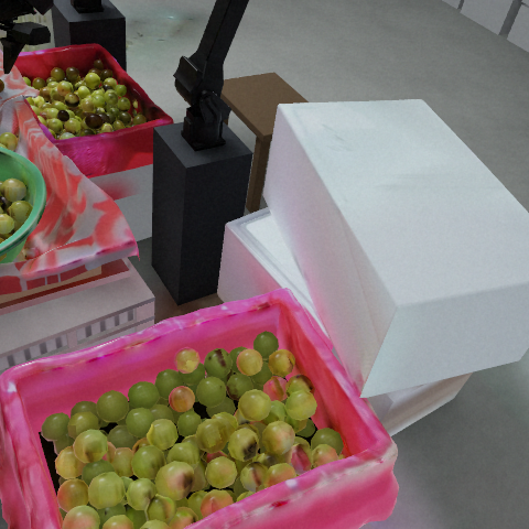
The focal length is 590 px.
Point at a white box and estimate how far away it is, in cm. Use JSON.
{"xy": [375, 176], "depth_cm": 79.3}
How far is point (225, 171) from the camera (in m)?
1.111
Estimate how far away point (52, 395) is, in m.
0.743
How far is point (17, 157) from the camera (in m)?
0.849
